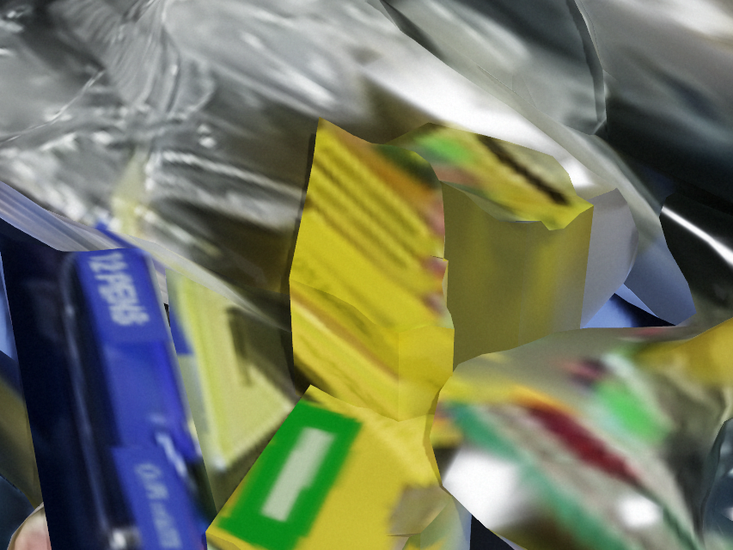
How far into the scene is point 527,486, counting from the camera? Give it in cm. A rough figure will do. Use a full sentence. The camera is separated from point 527,486 by 61 cm.
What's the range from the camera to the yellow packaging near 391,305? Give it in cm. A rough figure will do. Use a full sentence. The estimated depth of the yellow packaging near 391,305 from the camera is 61 cm.
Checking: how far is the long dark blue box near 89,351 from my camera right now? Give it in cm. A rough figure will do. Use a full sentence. From the lens, the long dark blue box near 89,351 is about 68 cm away.
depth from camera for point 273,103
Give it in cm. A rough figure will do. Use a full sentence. The camera's distance to point 273,103 comes out to 68 cm.
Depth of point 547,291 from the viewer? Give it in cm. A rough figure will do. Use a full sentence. Point 547,291 appears at a camera distance of 67 cm.
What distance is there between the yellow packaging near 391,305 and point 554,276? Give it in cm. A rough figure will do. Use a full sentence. The segment joining the yellow packaging near 391,305 and point 554,276 has a length of 8 cm.
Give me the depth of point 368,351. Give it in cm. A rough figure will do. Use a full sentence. The range from the camera to point 368,351 is 62 cm.
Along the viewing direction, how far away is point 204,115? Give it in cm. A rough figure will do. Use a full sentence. Seen from the camera, point 204,115 lies at a depth of 68 cm.
